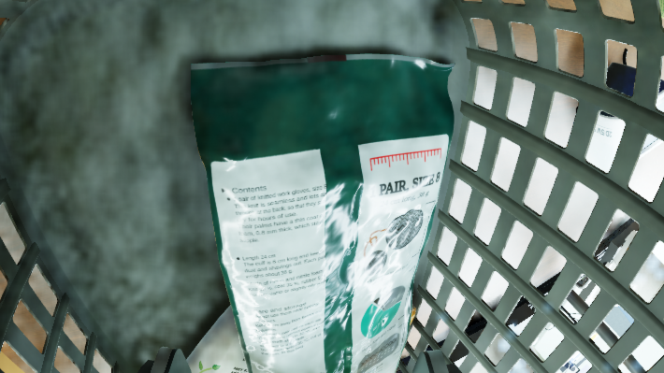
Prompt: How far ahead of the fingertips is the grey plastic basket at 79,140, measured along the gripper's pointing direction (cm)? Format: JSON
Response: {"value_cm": 4.6}

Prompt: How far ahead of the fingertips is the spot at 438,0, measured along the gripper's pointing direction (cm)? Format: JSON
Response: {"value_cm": 9.1}

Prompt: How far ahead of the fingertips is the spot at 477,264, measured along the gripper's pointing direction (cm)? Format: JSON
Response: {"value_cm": 19.7}

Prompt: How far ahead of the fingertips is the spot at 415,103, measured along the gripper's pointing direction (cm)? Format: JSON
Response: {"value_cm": 9.4}

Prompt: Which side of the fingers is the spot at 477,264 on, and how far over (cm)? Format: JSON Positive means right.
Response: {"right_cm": 19.2}

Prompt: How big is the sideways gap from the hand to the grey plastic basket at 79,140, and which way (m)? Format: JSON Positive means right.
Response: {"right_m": -0.098}

